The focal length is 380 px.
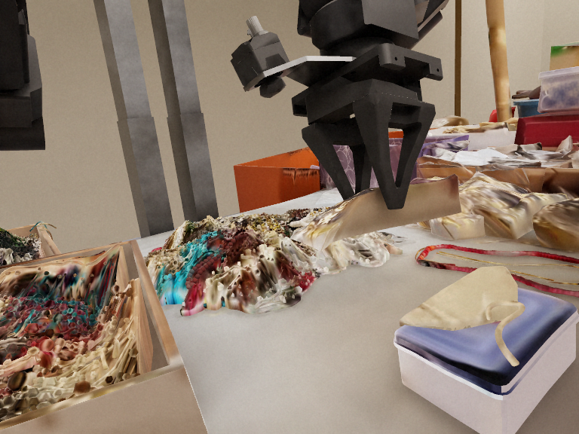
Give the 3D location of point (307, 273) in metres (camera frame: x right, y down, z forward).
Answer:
(0.019, 0.061, 0.403)

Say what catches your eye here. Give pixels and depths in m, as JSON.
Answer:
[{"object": "beige pouch", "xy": [457, 303], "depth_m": 0.234}]

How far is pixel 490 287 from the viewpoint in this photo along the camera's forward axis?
0.796 ft

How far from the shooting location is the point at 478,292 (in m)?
0.239

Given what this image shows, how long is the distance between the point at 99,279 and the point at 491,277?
0.313 m

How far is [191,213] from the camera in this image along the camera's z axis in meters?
0.760

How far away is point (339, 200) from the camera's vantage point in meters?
0.737

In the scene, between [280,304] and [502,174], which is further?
[502,174]

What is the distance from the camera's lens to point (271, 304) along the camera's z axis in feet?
1.128

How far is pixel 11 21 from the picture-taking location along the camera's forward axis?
302mm

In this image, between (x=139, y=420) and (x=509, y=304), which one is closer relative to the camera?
(x=139, y=420)

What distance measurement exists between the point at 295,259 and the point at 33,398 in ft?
0.920

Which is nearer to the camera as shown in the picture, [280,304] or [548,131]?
[280,304]

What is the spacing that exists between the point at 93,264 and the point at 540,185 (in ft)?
1.876

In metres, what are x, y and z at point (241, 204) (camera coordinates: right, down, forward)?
(-0.156, -0.041, 1.231)

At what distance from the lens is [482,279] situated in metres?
0.252

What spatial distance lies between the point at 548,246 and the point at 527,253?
37 millimetres

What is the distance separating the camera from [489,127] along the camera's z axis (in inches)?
31.35
